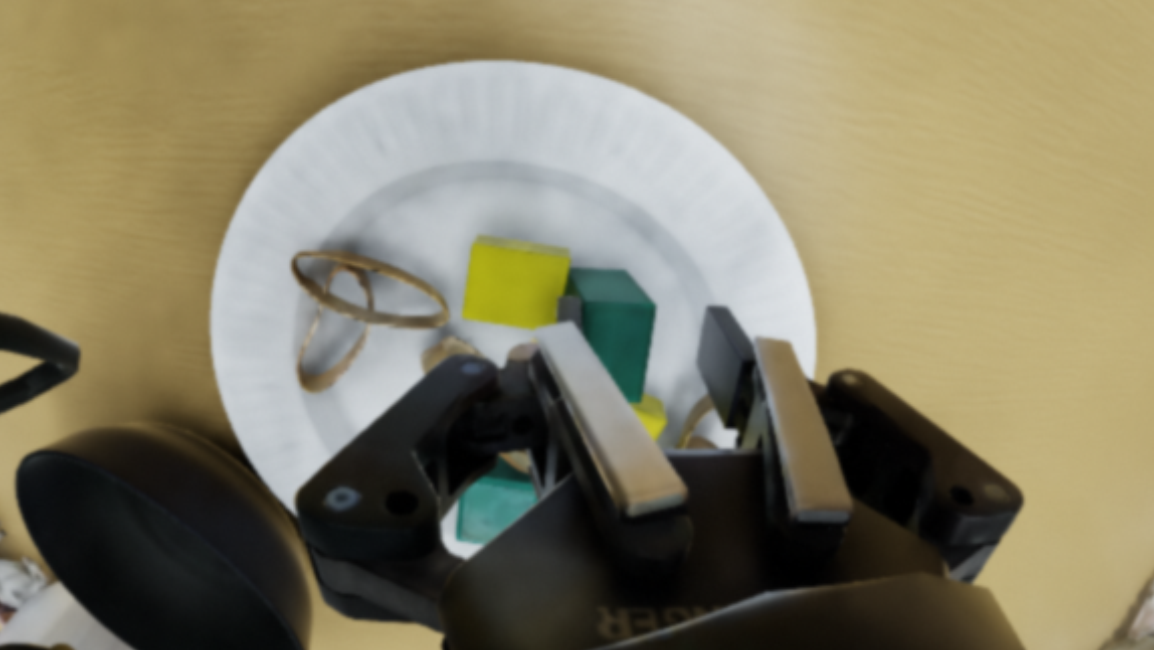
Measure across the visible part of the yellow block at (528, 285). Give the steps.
Real size ≈ 3.2 cm
Endpoints: (467, 275), (564, 291)
Size in the image = sqrt((564 - 467)^2 + (291 - 275)^2) = 98 px
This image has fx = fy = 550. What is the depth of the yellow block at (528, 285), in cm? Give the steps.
Depth = focal length * real size / size in the image = 550 * 3.2 / 98 = 18.0 cm
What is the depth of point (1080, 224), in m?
0.17
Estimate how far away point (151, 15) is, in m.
0.16
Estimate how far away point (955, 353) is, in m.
0.20
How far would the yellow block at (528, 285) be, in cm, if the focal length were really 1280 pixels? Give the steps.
Depth = focal length * real size / size in the image = 1280 * 3.2 / 98 = 41.8 cm
